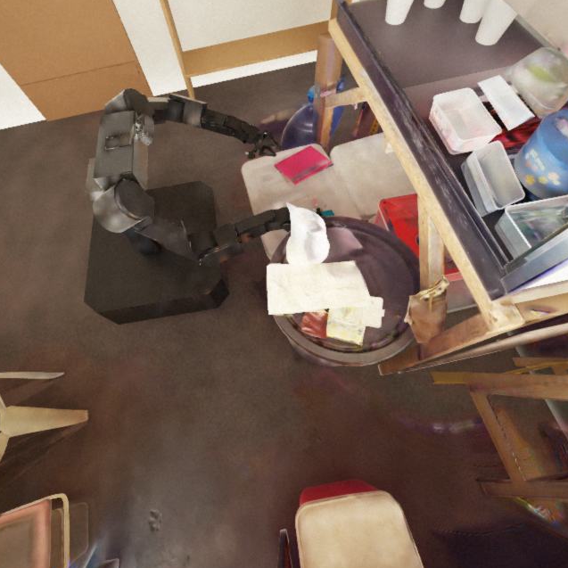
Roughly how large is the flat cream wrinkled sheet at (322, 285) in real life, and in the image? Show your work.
Real size ≈ 29.4 cm
Edges: (267, 289), (365, 283)
Size in pixels = sqrt((365 - 267)^2 + (289 - 283)^2) = 98 px
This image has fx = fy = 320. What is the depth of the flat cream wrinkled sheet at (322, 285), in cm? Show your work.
Depth = focal length * real size / size in pixels = 320 * 29.4 / 98 = 96.0 cm
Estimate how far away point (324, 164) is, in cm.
144.9
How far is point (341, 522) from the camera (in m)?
0.861
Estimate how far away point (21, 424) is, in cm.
111.1
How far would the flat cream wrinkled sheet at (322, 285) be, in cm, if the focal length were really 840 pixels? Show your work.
Depth = focal length * real size / size in pixels = 840 * 29.4 / 98 = 252.0 cm
